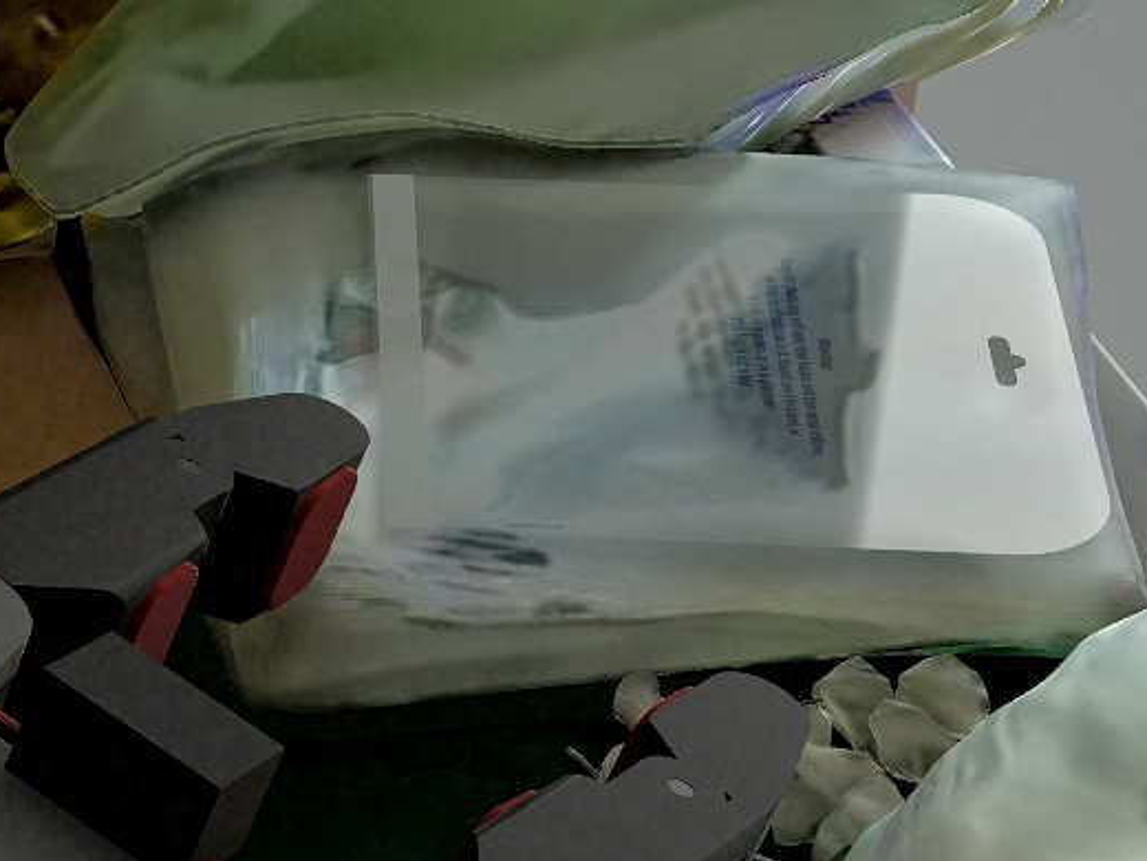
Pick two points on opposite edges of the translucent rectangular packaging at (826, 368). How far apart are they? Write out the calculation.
Actual size: about 19.0 cm
Edges: (375, 353), (1078, 377)
Apparent size = sqrt((1078 - 375)^2 + (377 - 353)^2) = 703 px
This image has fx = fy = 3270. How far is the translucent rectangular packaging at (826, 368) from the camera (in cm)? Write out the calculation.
Distance from the camera = focal length * actual size / apparent size = 3270 * 19.0 / 703 = 88.4 cm
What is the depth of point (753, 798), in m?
0.70
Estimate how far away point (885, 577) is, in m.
0.83
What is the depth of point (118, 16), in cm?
97.5
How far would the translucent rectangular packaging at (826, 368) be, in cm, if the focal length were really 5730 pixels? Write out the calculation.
Distance from the camera = focal length * actual size / apparent size = 5730 * 19.0 / 703 = 154.9 cm
